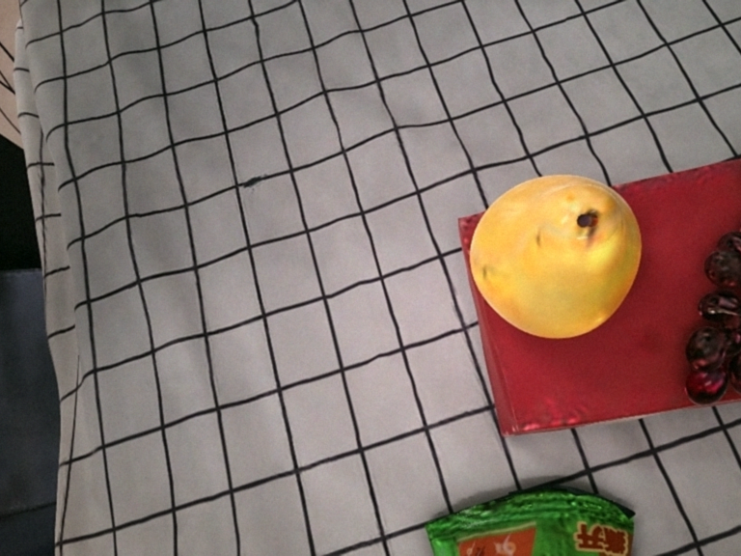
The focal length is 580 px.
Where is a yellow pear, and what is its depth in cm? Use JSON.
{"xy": [562, 256], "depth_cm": 21.1}
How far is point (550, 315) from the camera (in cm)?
24.1
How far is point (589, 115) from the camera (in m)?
0.376
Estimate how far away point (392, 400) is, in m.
0.334
